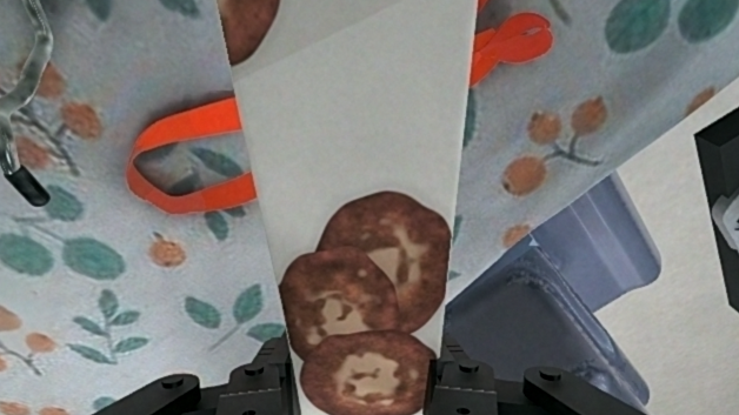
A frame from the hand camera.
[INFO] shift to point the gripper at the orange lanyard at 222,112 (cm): 7.4 to the left, then 9.3 up
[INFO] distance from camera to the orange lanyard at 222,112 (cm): 23.1
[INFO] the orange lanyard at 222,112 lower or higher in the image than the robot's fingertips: higher
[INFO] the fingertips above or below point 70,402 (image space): above
